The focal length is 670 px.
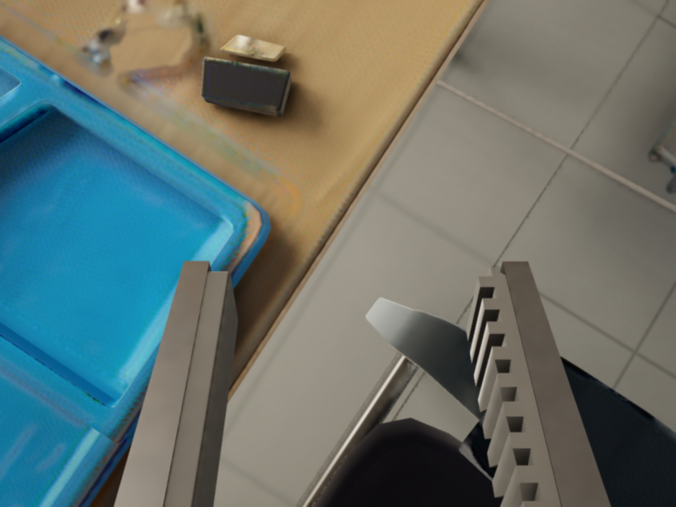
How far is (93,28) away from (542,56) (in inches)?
33.32

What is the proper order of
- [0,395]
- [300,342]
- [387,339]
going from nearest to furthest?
[0,395], [387,339], [300,342]

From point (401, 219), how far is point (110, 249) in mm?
760

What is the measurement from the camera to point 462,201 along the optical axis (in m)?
0.877

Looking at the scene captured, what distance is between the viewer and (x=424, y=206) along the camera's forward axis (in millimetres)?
876

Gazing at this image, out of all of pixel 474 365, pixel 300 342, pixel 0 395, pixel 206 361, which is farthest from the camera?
pixel 300 342

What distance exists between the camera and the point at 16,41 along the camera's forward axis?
131 millimetres

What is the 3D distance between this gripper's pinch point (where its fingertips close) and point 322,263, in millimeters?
775

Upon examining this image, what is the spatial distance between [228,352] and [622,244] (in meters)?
0.875

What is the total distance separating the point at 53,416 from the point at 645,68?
36.64 inches

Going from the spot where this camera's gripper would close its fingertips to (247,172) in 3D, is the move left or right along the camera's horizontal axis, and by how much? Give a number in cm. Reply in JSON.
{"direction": "left", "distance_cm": 2.0}

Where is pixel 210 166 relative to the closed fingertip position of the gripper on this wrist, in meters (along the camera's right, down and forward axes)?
(-0.027, -0.023, 0.032)

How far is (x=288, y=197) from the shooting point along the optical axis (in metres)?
0.130

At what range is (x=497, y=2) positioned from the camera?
88.9 cm

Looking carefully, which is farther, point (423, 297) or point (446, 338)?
point (423, 297)

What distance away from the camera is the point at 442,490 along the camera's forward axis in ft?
1.340

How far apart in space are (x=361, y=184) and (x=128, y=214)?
0.146 ft

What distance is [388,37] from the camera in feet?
0.431

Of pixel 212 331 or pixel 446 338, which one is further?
pixel 446 338

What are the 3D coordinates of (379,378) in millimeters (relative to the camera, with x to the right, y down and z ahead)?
(29, 88, 475)

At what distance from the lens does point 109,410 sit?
0.122 m

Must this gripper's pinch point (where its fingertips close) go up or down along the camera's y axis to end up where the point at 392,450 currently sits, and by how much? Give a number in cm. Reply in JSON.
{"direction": "down", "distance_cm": 11.5}

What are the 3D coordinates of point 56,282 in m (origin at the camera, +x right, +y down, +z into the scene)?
(-0.053, 0.006, 0.127)

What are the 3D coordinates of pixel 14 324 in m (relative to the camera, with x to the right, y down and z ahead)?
(-0.061, 0.013, 0.126)

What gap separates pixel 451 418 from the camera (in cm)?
86.6

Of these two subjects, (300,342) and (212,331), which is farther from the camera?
(300,342)

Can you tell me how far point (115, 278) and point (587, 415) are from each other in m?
0.176
